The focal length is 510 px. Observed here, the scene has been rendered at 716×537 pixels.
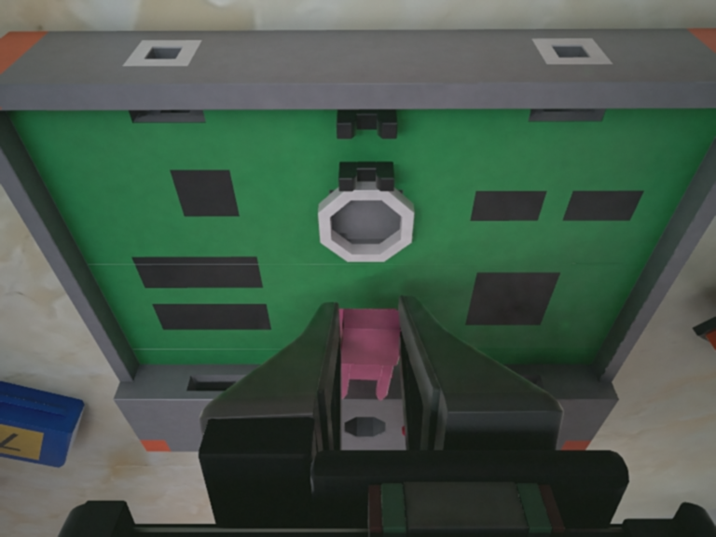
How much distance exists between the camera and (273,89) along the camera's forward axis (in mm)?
127

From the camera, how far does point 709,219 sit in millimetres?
156

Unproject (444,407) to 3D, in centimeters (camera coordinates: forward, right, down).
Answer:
(9.4, 1.6, 2.5)

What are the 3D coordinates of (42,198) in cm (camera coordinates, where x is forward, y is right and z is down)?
(15.7, -9.6, -2.2)

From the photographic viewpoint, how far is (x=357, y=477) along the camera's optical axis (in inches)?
3.24

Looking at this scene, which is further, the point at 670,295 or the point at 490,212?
the point at 670,295

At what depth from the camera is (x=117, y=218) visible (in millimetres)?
168

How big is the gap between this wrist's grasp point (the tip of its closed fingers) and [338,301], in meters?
0.029

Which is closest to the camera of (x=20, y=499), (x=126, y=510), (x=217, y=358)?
(x=126, y=510)

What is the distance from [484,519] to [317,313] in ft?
0.283

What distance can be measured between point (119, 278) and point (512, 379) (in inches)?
5.80

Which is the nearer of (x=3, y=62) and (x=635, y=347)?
(x=3, y=62)

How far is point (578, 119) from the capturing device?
0.143 m

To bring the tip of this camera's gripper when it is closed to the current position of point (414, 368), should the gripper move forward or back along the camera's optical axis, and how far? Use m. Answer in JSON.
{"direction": "back", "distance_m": 0.044}

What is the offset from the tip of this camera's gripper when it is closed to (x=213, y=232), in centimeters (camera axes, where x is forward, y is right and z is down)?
(0.2, -5.3, -2.8)

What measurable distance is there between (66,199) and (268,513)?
0.122 meters

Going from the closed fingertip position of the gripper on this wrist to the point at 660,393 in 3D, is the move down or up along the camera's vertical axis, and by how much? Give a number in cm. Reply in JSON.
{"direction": "down", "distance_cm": 5.5}

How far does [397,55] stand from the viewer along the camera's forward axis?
5.41 inches

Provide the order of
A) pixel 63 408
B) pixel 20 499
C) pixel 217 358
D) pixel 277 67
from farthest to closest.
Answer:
1. pixel 20 499
2. pixel 63 408
3. pixel 217 358
4. pixel 277 67

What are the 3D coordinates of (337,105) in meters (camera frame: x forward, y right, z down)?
(0.130, -0.005, -0.041)

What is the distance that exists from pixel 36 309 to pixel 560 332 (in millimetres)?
236

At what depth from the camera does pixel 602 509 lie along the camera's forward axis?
8.6cm

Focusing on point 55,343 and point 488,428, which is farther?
point 55,343

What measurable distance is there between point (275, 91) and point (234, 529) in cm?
9.7

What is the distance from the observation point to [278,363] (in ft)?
0.372

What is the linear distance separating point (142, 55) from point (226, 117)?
1.06 inches

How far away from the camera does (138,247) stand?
0.177m
